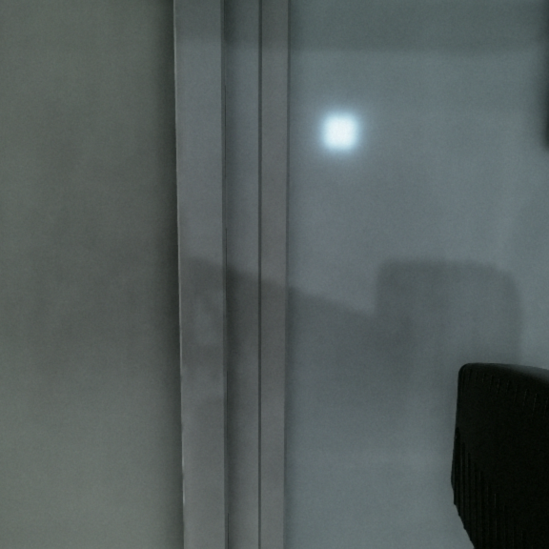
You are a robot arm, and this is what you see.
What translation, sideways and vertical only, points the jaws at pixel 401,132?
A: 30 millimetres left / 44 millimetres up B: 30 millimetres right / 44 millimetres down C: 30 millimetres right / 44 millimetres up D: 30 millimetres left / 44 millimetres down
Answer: C: 30 millimetres right / 44 millimetres up
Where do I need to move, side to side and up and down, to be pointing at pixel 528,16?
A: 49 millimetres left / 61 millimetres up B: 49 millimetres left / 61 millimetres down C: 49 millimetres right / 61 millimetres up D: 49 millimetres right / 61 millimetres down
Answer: C: 49 millimetres right / 61 millimetres up
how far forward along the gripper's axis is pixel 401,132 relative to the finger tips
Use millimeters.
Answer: 12 millimetres.
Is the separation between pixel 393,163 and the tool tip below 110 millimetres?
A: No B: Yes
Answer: B: Yes
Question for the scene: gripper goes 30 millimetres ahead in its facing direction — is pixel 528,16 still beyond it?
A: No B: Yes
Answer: A: No
